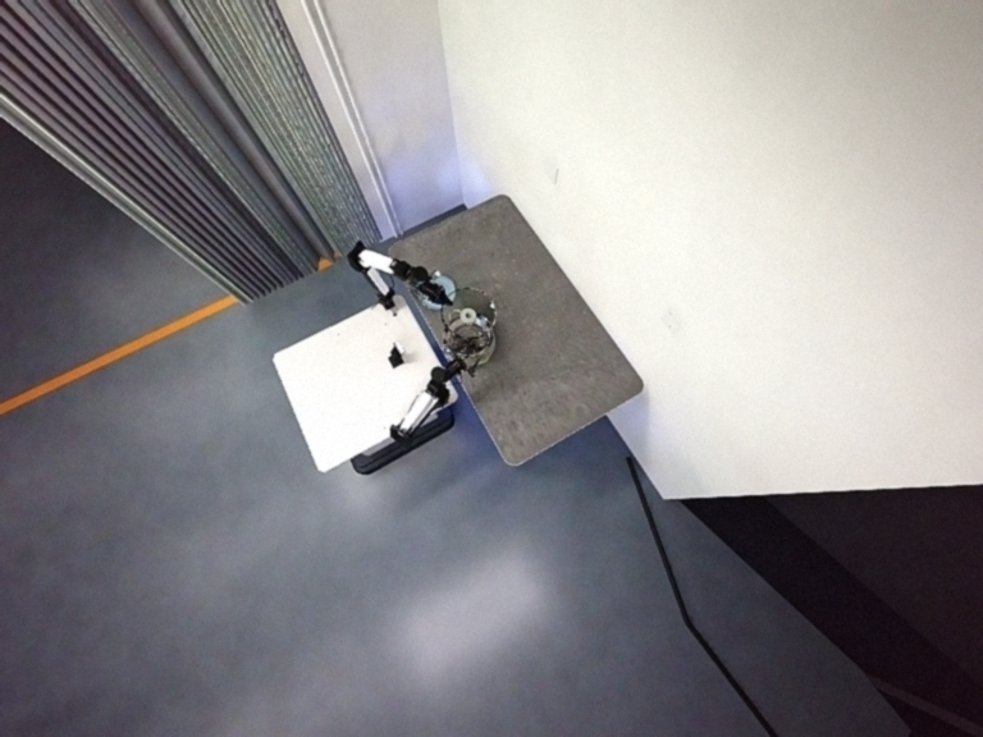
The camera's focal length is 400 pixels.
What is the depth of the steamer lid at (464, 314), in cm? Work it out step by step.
Real size ≈ 23.9 cm
Edges: (440, 314), (496, 314)
Apparent size = 496 - 440 = 56 px
Distance from the camera = focal length · real size / apparent size = 400 · 23.9 / 56 = 170.7 cm
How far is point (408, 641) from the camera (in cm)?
226.5
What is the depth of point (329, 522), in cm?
248.2
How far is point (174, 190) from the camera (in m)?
2.058
